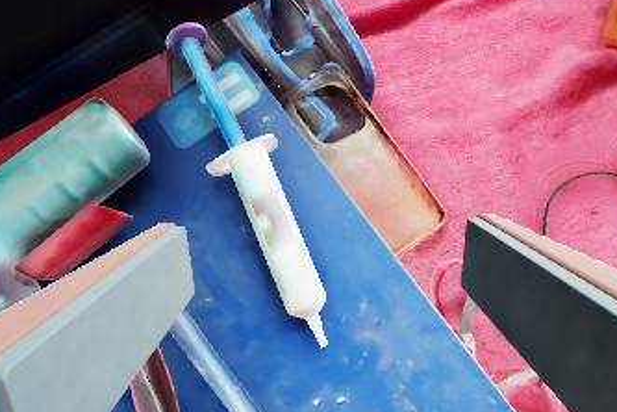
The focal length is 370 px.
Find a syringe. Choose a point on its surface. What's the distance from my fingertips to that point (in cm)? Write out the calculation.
Where the fingertips would meet: pixel (325, 244), depth ≈ 10.9 cm
Syringe: pixel (264, 218), depth ≈ 16.1 cm
Forward = object depth - fingertip depth = 16.1 - 10.9 = 5.2 cm
Right of the fingertips ≈ -2.5 cm
Down from the fingertips ≈ -1.1 cm
Straight-line distance = √(forward² + right² + down²) = √(5.2² + (-2.5)² + (-1.1)²) = 5.9 cm
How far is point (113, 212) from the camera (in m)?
0.157
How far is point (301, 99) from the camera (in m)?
0.316
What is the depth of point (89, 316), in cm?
5.6
